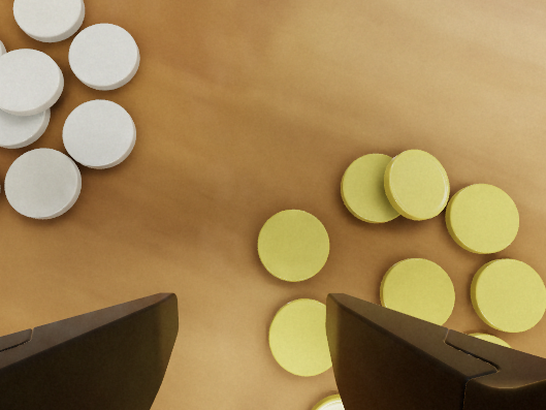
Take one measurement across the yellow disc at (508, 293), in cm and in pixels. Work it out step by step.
Actual size ≈ 2.8 cm
Opposite edges: (508, 259), (508, 332)
Size in the image = 332 − 259 = 73 px
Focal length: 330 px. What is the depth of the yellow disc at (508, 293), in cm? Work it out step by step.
Distance = focal length × actual size / size in the image = 330 × 2.8 / 73 = 12.7 cm
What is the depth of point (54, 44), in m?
0.142
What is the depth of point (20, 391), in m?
0.037
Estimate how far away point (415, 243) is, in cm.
13.5
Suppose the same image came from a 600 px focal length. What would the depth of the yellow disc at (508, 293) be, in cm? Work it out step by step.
Distance = focal length × actual size / size in the image = 600 × 2.8 / 73 = 23.0 cm
